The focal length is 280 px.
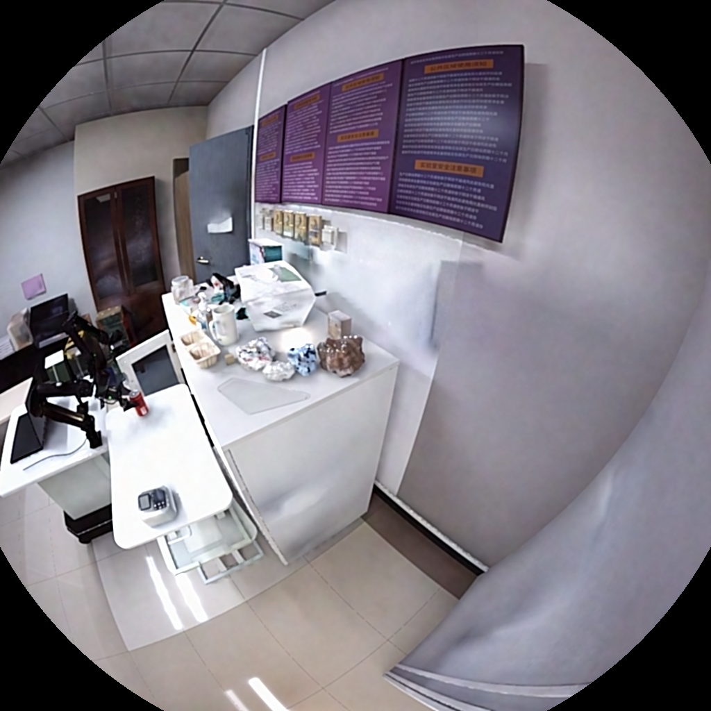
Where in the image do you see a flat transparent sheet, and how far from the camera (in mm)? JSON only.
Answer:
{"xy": [258, 395], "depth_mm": 704}

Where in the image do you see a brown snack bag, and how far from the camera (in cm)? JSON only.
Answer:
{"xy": [330, 353], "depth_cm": 76.2}

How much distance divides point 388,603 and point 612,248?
1698 mm

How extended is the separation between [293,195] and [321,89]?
0.557 meters

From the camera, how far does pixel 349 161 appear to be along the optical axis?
0.868m

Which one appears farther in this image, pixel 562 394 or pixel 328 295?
pixel 328 295

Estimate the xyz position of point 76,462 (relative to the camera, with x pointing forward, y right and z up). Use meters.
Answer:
(0.709, -1.216, -0.465)

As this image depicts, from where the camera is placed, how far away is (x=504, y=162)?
1.629 feet

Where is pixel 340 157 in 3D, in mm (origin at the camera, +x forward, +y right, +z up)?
(892, -58, 771)

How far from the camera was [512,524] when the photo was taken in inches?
34.73

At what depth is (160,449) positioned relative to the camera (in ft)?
2.780

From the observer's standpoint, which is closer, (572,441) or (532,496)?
(572,441)

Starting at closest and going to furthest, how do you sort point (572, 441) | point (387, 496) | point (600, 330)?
point (600, 330)
point (572, 441)
point (387, 496)

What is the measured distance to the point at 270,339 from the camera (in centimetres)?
94.7

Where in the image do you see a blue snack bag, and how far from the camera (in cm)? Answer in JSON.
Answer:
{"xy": [305, 360], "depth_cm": 76.1}

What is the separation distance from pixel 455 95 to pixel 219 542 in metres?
1.792

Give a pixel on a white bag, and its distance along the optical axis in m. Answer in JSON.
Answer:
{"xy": [264, 300], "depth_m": 0.889}

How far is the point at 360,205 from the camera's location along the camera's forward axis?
911 millimetres

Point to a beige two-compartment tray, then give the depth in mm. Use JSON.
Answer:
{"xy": [210, 351], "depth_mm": 833}

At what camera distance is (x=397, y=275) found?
97.4cm

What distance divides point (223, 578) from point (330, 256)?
1.752 m

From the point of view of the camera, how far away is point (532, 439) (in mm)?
751
